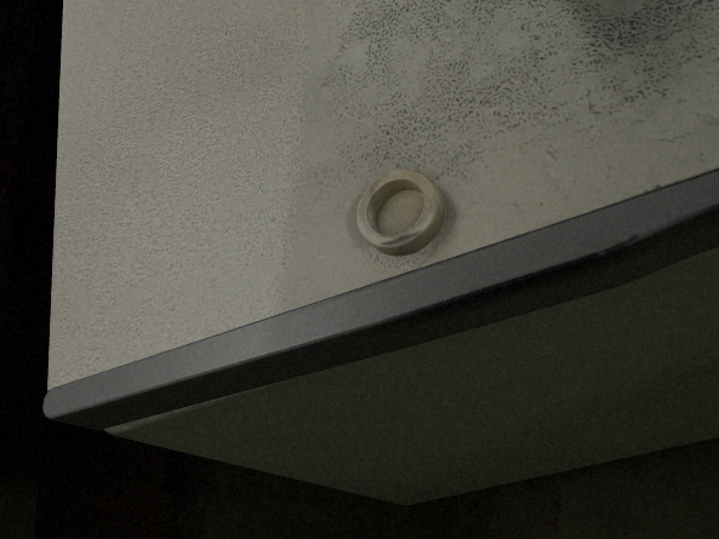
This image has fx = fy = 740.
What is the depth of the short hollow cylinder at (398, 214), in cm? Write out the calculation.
Actual size ~ 6.2 cm
Edges: (371, 243), (432, 181)
Size in the image = sqrt((432 - 371)**2 + (243 - 181)**2) = 87 px
Distance from the camera = focal length * actual size / size in the image = 740 * 6.2 / 87 = 52.7 cm
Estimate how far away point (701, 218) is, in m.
0.450
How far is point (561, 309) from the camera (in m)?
0.568
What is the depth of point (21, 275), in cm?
177.4
